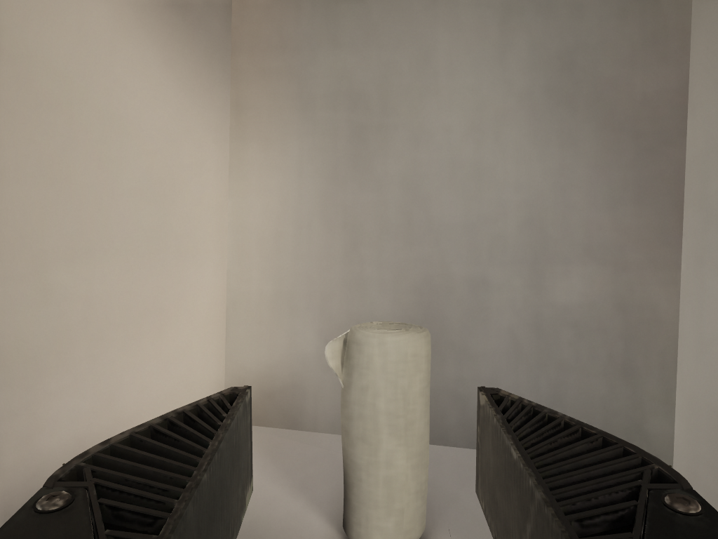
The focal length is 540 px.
Q1. Which has more distance from the camera: the spot at (709, 532) or the spot at (402, 417)?
a. the spot at (709, 532)
b. the spot at (402, 417)
A1. b

Q2. Depth to the spot at (538, 515), please.
a. 8cm
b. 13cm
c. 5cm
d. 4cm
A2. a

Q3. Measure the spot at (538, 515) to the small white cylinder near (384, 372), straight line.
a. 20cm
b. 13cm
A3. b

Q4. In this image, which is closer: the spot at (354, 379) or the spot at (566, 416)?
a. the spot at (566, 416)
b. the spot at (354, 379)
A4. a

Q5. From the spot at (709, 532), how far is the spot at (566, 416)?
a. 4cm
b. 2cm
A5. a

